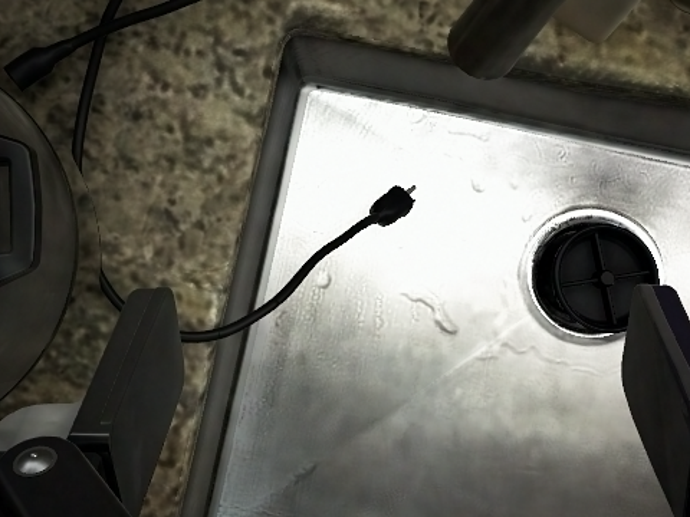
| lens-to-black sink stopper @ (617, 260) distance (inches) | 28.8 |
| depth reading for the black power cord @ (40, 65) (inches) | 22.5 |
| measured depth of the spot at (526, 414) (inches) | 29.2 |
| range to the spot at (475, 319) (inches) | 29.4 |
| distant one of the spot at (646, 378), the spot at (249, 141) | spot at (249, 141) |
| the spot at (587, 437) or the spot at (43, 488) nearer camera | spot at (43, 488) |
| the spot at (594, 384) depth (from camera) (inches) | 29.2 |
